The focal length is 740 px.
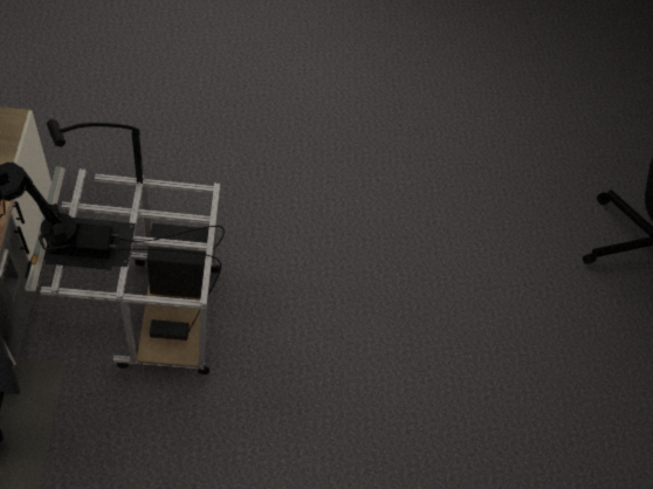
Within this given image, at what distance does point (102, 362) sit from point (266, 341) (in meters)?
0.623

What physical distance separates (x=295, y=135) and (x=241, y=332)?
104.1 centimetres

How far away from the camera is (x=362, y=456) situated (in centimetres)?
269.9

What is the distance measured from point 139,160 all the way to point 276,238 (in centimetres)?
90.8

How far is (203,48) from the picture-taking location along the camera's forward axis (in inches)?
143.04

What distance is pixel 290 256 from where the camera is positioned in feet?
10.146

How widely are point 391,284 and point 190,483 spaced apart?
1.141m

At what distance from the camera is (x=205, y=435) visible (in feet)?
8.679

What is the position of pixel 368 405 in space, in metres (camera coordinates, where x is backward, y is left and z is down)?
(-2.806, -0.158, 0.612)

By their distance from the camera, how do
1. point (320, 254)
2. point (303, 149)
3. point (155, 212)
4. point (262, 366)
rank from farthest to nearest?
point (303, 149) → point (320, 254) → point (262, 366) → point (155, 212)

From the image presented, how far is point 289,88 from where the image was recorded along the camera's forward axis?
11.763 ft

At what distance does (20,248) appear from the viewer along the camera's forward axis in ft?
8.338

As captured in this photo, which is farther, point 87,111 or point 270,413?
point 87,111

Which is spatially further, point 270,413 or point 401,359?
point 401,359

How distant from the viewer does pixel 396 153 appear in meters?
3.475

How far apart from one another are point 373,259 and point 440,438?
2.606 ft

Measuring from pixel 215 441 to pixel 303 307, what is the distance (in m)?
0.646

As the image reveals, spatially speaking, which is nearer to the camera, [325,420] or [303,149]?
[325,420]

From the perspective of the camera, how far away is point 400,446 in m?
2.743

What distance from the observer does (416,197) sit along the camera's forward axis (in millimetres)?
3361

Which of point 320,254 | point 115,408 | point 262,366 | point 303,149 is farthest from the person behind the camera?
point 303,149

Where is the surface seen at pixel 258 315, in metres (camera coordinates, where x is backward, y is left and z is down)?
(-2.928, 0.273, 0.282)

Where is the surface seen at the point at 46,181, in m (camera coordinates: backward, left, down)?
(-2.966, 1.140, -0.255)
